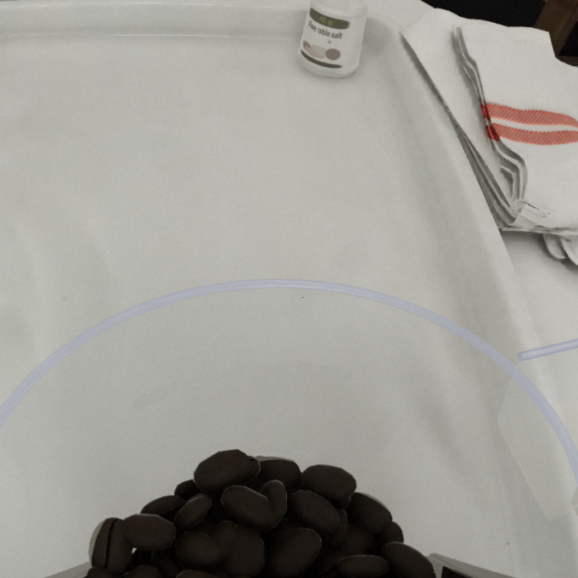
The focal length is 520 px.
Query: Which is at a greater distance from the camera, pixel (365, 137) or the white towel at (550, 169)?
Result: Farther: pixel (365, 137)
Query: Next, the distance between the white towel at (550, 169) and pixel (159, 269). Measure in inches.
Result: Somewhere around 8.3 inches.
Query: Pixel (114, 140) is further than pixel (450, 574) by how much (inches)?
Result: I'd say 7.3 inches.
Query: Range to pixel (281, 520) (inches)?
Result: I'd estimate 4.3 inches.
